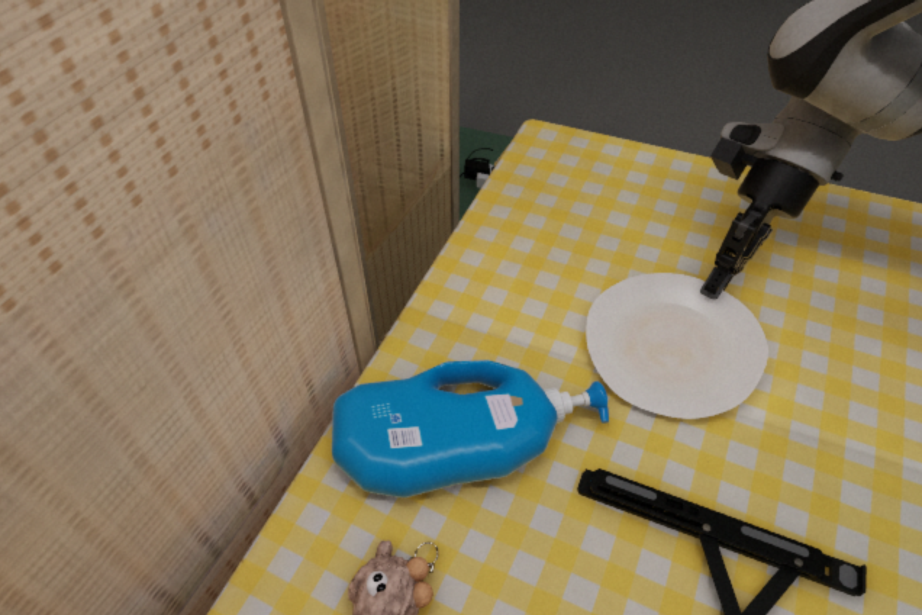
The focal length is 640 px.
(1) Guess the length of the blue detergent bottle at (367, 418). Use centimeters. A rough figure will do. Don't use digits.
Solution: twenty-four centimetres
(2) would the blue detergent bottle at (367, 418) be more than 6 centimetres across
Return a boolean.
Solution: true
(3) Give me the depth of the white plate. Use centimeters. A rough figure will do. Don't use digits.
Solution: seventy-nine centimetres
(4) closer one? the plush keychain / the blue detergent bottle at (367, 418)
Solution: the plush keychain
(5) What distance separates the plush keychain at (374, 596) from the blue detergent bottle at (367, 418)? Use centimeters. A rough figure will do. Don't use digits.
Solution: eighteen centimetres
